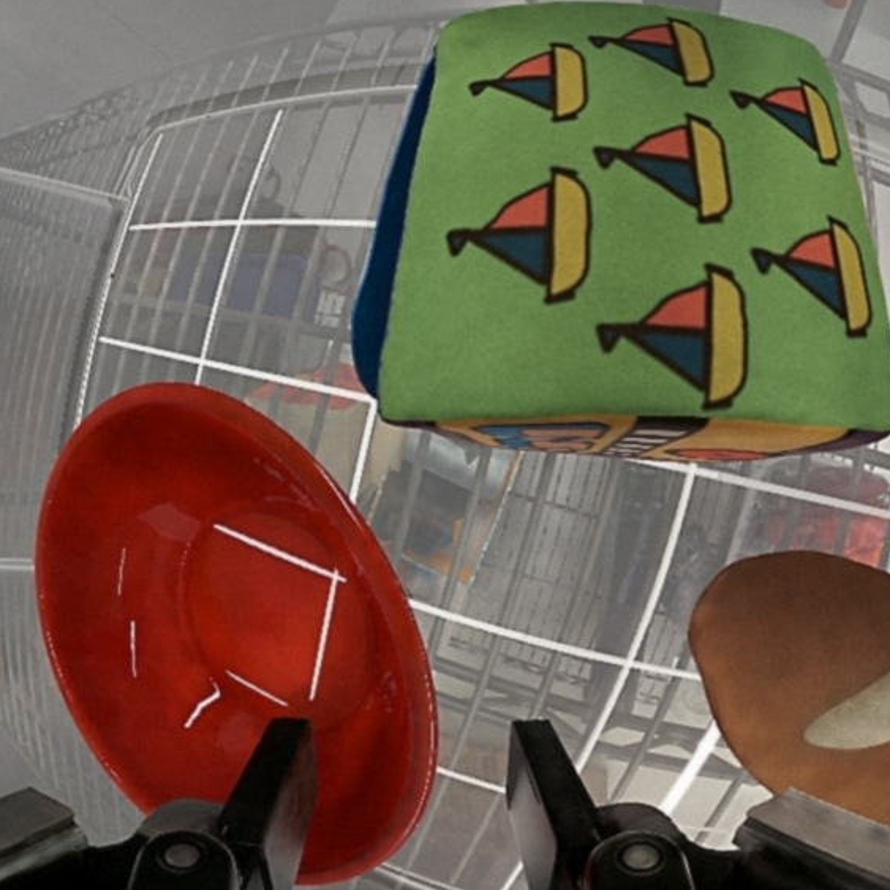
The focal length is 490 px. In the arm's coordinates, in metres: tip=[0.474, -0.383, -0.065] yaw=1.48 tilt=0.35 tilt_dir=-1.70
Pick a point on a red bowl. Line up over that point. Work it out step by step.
Red bowl: at (141, 456)
Spot straight below the gripper: (424, 736)
Error right in the picture ≈ -0.109 m
Error up in the picture ≈ 0.057 m
Picture right, in the arm's axes = (cos(yaw), sin(yaw)) = (cos(1.48), sin(1.48)) = (0.091, 0.996)
Picture up, in the arm's axes = (-sin(yaw), cos(yaw)) = (-0.996, 0.091)
Move = error right * picture right + error up * picture up = -0.109 * (0.091, 0.996) + 0.057 * (-0.996, 0.091) = (-0.067, -0.103) m
Goal = tip + move = (0.474, -0.383) + (-0.067, -0.103) = (0.407, -0.486) m
Distance to move = sqrt((-0.067)^2 + (-0.103)^2) = 0.123 m
Already lined up (within 0.02 m)? 0.123 >= 0.02, so no
